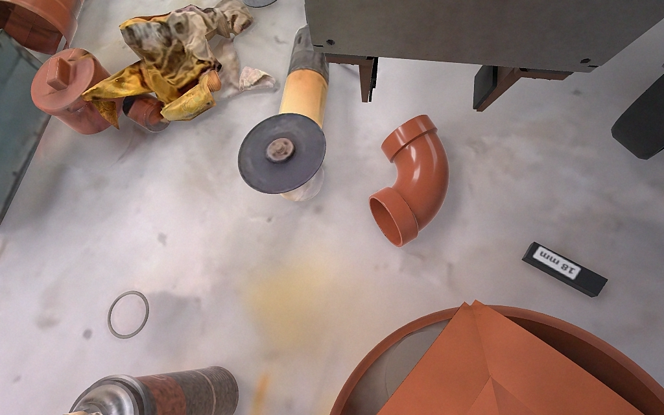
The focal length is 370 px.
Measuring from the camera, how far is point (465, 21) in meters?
0.159

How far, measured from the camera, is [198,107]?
554mm

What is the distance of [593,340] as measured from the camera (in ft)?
0.377

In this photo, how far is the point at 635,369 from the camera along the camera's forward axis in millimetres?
108

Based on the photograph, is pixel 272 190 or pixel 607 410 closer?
pixel 607 410

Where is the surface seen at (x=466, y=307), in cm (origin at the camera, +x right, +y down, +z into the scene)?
(4.4, 3.3, 12.1)

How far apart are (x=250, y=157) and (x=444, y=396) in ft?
1.181

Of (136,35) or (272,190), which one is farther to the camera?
(136,35)

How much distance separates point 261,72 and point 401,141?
10.63 inches

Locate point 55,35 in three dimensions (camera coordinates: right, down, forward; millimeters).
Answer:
(-537, -333, 715)

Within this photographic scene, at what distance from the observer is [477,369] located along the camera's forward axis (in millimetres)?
107

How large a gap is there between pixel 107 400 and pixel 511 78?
0.353 metres

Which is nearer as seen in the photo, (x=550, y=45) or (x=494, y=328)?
(x=494, y=328)

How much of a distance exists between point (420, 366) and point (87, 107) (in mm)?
636

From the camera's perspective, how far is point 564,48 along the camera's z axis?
0.557 ft

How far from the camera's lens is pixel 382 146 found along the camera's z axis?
1.478 feet

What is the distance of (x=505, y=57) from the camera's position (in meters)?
0.181
